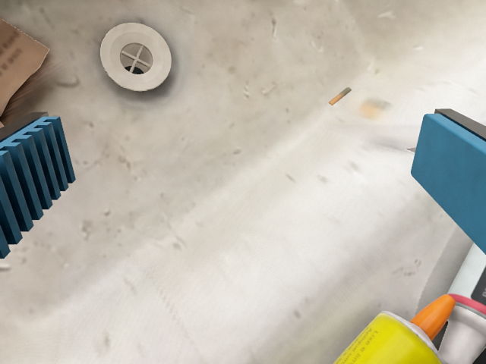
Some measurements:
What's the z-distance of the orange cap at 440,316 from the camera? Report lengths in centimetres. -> Around 17 centimetres
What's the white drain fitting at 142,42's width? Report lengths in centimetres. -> Around 5 centimetres
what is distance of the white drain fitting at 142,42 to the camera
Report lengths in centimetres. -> Around 27 centimetres
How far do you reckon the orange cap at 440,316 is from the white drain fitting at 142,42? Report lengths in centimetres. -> Around 26 centimetres
